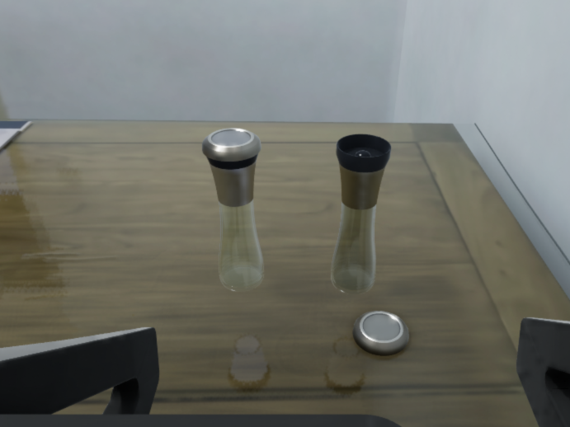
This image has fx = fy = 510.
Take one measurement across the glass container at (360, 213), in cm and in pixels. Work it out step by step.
Real size ≈ 19.6 cm
Opposite edges: (357, 294), (364, 134)
Size in pixels = √((364 - 357)² + (294 - 134)²) = 160 px
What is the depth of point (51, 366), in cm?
7.8
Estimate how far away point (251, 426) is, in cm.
4.5
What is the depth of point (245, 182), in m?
0.56
